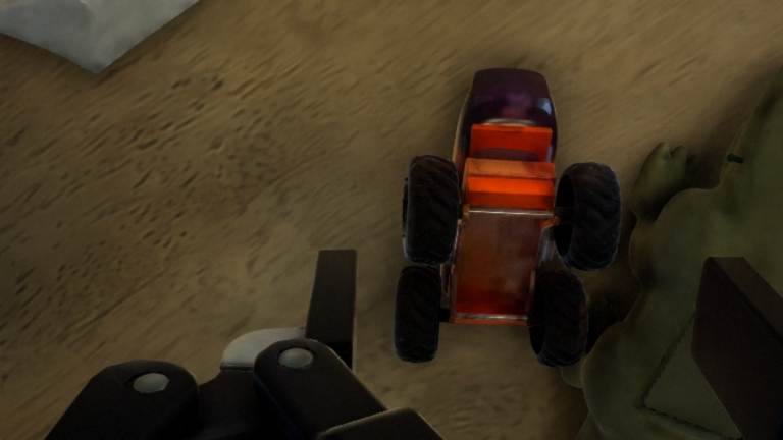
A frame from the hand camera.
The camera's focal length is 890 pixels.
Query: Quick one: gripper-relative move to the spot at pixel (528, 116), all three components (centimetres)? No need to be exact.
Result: The move is 1 centimetre to the right, 1 centimetre up and 7 centimetres forward.
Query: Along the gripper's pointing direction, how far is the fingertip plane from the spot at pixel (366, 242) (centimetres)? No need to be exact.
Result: Around 10 centimetres to go.
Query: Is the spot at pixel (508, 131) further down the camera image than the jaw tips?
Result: No.
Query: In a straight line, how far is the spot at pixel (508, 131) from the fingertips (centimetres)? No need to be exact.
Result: About 7 centimetres from the spot at pixel (508, 131).
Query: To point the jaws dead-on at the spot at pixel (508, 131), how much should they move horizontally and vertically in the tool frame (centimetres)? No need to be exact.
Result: In the end effector's frame, pointing the fingers straight at the spot at pixel (508, 131) calls for a shift of 1 centimetre to the right and 1 centimetre up.
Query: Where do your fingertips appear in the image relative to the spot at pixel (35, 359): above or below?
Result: In the image, the fingertips are above the spot at pixel (35, 359).
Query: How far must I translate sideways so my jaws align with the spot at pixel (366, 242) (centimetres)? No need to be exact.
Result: Approximately 3 centimetres to the left.
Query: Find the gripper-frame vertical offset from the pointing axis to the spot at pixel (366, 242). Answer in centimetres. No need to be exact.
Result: The up/down offset of the spot at pixel (366, 242) from the tool axis, in gripper coordinates, is 3 centimetres down.
